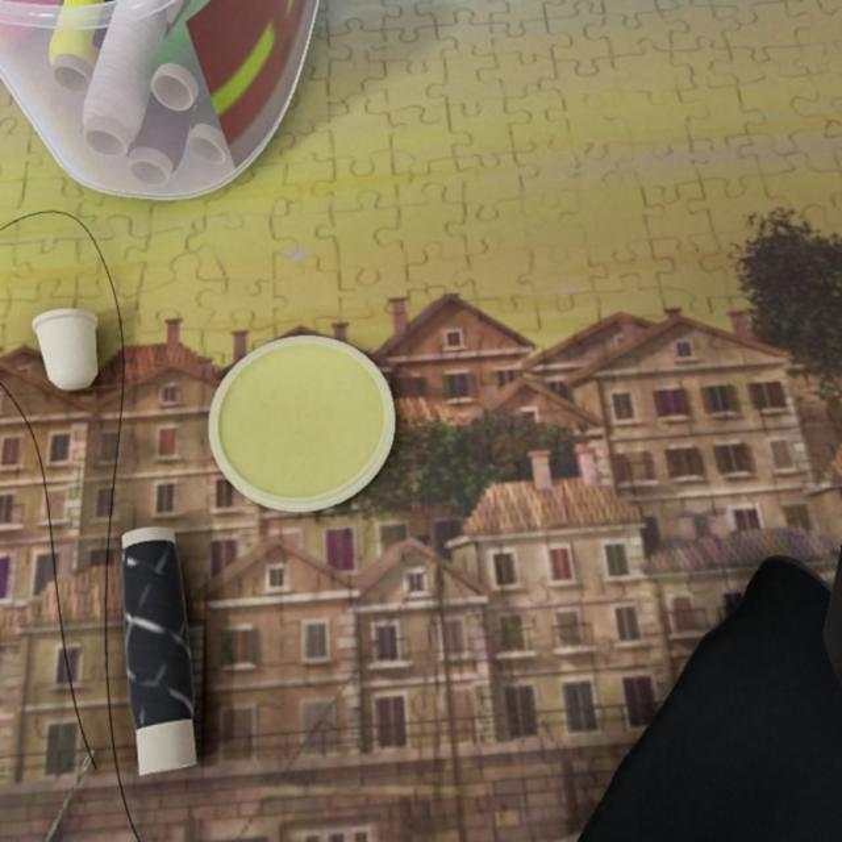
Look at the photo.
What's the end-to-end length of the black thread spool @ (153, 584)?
~5.2 cm
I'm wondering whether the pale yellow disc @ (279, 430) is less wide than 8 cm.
yes
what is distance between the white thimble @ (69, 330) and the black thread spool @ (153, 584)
~7.0 cm
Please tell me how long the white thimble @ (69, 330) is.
~2.0 cm
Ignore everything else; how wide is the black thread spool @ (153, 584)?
~1.3 cm
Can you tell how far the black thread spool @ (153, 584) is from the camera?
~18.2 cm
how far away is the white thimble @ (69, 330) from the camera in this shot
~20.6 cm
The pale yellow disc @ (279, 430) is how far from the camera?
~20.5 cm
